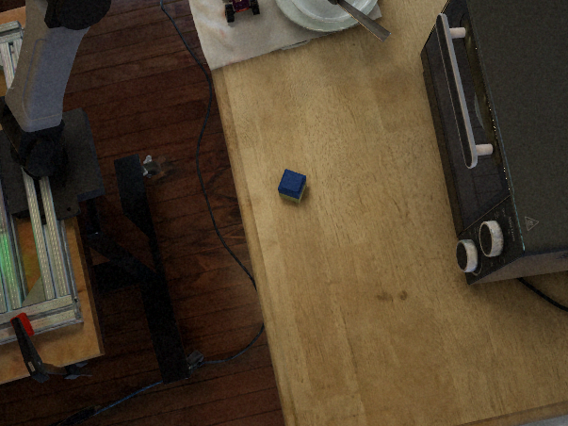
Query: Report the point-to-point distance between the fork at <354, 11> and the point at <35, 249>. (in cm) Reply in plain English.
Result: The estimated distance from the point at <35, 249> to the fork at <354, 11> is 60.6cm.
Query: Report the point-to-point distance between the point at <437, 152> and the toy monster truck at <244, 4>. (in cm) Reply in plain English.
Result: The estimated distance from the toy monster truck at <244, 4> to the point at <437, 152> is 37.2cm.
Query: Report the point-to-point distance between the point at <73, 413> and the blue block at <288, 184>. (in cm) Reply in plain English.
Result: The estimated distance from the blue block at <288, 184> to the point at <73, 413> is 118.7cm.
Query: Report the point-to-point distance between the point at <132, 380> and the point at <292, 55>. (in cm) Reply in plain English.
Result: The estimated distance from the point at <292, 55> to the point at <132, 380> is 112.8cm.
